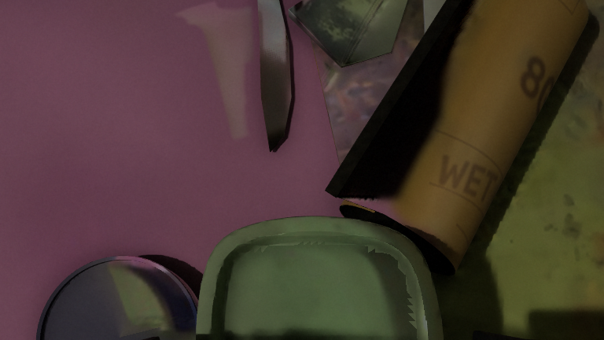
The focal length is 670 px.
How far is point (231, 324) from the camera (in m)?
0.233
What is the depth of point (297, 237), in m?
0.233
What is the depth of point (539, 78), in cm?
28.4
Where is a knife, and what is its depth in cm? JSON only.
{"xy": [280, 75], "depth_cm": 33.3}
